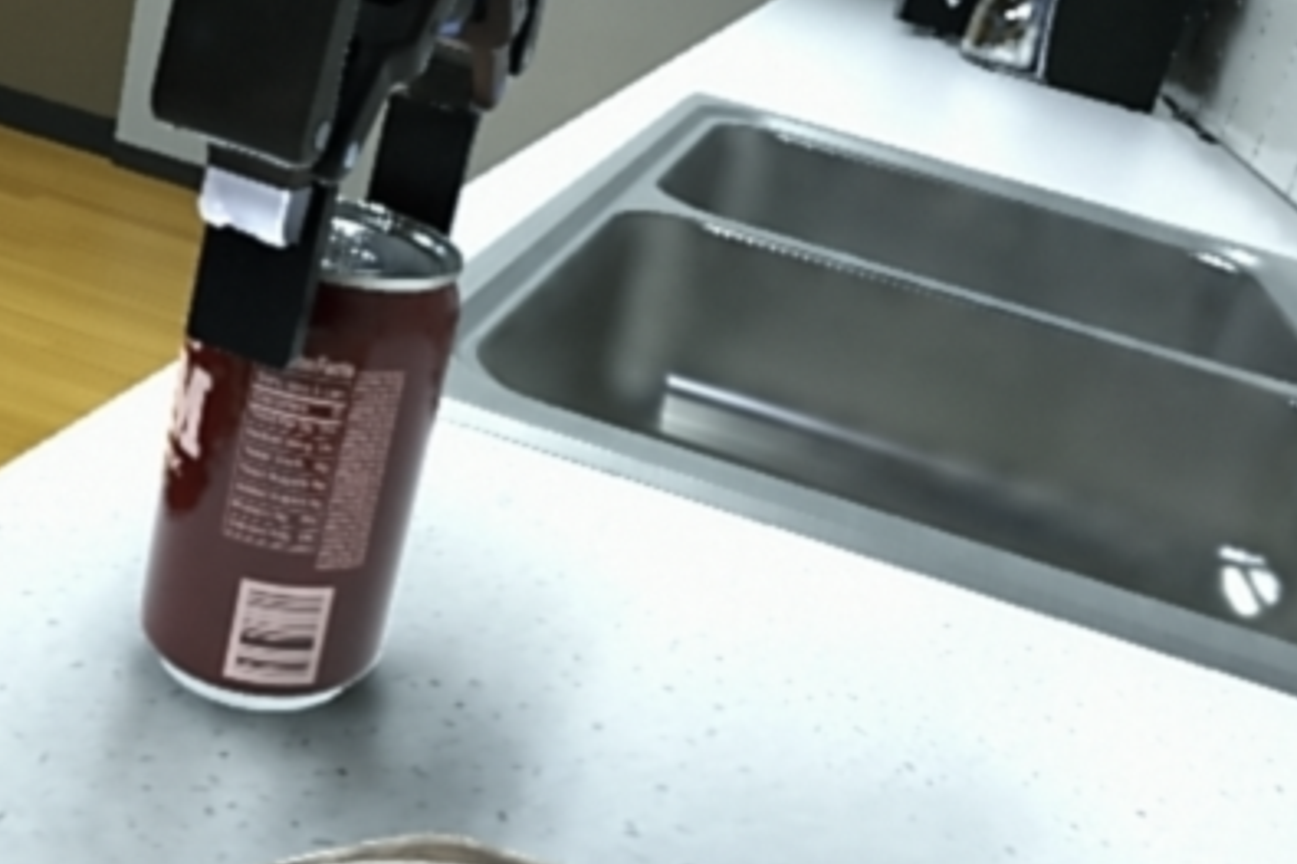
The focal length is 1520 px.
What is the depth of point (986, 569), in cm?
49.4
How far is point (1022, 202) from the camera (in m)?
1.22
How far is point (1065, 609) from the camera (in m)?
0.48
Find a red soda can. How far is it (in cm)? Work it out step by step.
Pixel: (277, 609)
Edges: (234, 706), (351, 200)
Size in the image = √((351 − 234)² + (706 − 200)²) = 519 px
Real size ≈ 11.5 cm
Distance from the camera = focal length × real size / size in the image = 1520 × 11.5 / 519 = 33.7 cm
